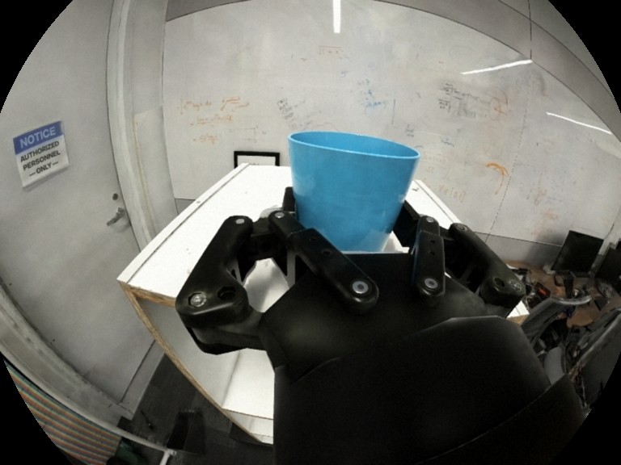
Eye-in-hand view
Can you tell how far the chair at (541, 315) is from the camera?
=> 25.2 in.
Would the spot at (260, 152) be more than 32 in from the camera in this shot?
=> Yes.
Need the closer of the spot at (421, 245) and the spot at (187, 253) to the camera.
=> The spot at (421, 245).
The spot at (323, 249) vs the spot at (485, 225): is the first one nearer the camera?
=> Yes.
Need depth of the spot at (424, 43) from the camera.
=> 29.6 in.
Distance of the spot at (217, 347) from the lens?
=> 2.7 in.
From the chair at (541, 315), how far is the spot at (485, 225)?
=> 28.4 in.
